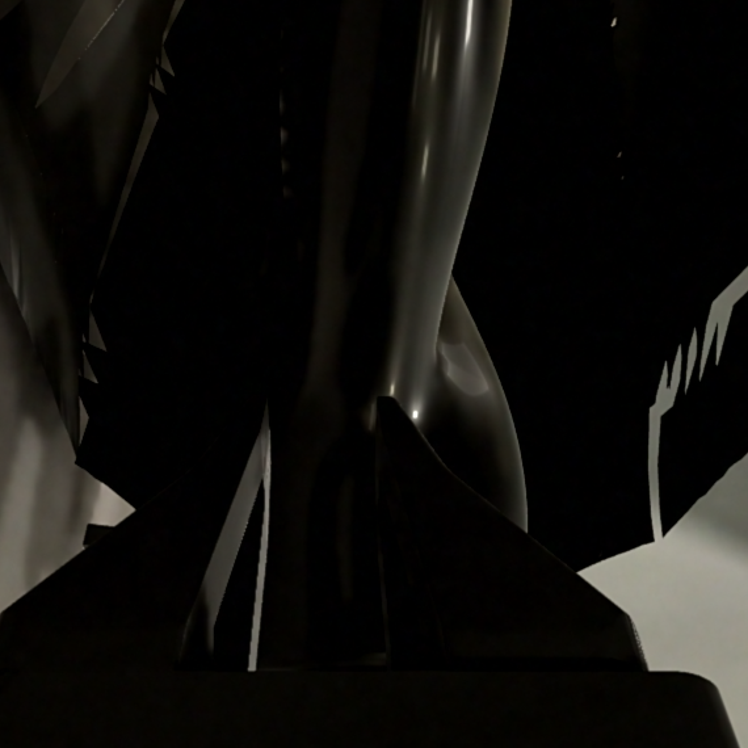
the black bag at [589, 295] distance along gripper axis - 97mm
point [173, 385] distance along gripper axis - 76mm
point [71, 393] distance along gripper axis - 42mm
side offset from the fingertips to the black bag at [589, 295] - 73mm right
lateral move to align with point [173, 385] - 41mm left
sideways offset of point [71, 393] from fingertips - 58mm left
